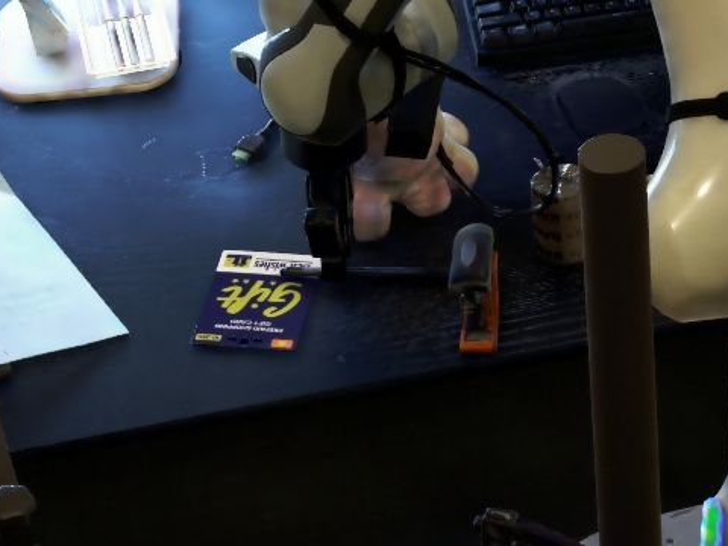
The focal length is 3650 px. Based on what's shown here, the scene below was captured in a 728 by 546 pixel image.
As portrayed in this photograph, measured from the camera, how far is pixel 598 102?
133.09 inches

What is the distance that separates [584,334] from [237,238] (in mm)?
346

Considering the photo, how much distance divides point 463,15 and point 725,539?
93.4 centimetres

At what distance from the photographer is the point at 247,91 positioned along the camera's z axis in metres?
3.442

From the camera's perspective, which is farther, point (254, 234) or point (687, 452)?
point (687, 452)

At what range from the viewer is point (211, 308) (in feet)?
10.425

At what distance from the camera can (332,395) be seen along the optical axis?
3.085 m

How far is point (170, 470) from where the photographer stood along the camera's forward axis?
4.138 m

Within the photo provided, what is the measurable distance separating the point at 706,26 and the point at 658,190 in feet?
0.384

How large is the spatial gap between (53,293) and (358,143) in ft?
1.056

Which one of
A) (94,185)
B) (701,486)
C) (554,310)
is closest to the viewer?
(554,310)

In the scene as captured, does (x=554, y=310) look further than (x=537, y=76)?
No

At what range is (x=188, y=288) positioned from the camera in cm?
320.8

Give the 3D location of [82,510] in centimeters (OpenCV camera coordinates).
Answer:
(-31.6, 26.7, 409.7)

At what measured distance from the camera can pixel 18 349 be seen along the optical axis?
3.129 m

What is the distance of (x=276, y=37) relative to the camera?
289.8cm

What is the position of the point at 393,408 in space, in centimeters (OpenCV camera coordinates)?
(3.4, 15.6, 419.2)
